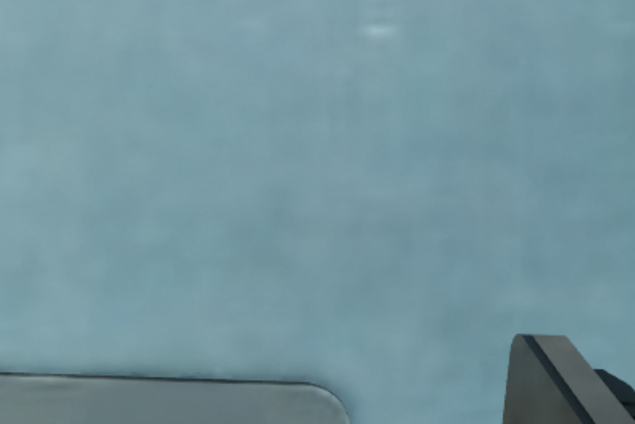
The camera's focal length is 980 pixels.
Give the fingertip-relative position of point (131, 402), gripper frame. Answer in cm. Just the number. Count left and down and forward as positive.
4, 8, 16
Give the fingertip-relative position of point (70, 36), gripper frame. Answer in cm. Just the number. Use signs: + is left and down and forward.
5, -4, 16
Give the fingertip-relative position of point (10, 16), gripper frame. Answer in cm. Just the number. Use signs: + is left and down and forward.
7, -4, 16
